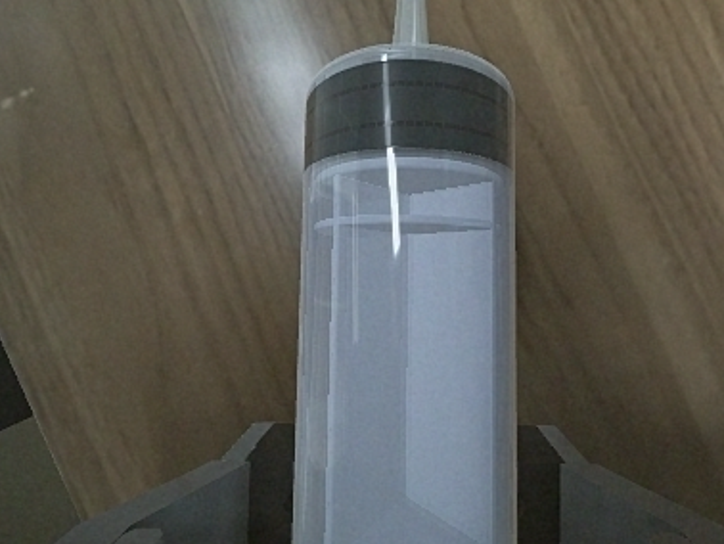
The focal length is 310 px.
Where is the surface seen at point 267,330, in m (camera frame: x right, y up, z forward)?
(-0.030, -0.018, 0.115)

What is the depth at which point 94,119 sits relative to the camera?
118 mm

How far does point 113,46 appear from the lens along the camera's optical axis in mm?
114

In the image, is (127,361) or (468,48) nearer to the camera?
(468,48)

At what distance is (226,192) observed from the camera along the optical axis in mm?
113

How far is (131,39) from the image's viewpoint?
0.113 metres

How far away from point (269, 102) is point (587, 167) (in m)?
0.113

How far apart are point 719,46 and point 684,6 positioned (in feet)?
0.061

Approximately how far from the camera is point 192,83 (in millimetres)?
111

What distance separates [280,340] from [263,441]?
41 millimetres

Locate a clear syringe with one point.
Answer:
(361, 428)

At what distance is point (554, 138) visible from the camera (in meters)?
0.093

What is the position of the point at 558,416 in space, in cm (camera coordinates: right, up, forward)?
(7.0, -4.9, 10.1)

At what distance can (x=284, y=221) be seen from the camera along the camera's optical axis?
110 mm

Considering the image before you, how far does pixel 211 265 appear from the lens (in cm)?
11.6

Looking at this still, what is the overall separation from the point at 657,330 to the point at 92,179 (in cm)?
20.3

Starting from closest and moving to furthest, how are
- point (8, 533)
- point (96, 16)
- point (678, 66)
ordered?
point (678, 66) < point (96, 16) < point (8, 533)

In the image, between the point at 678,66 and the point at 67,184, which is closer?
the point at 678,66
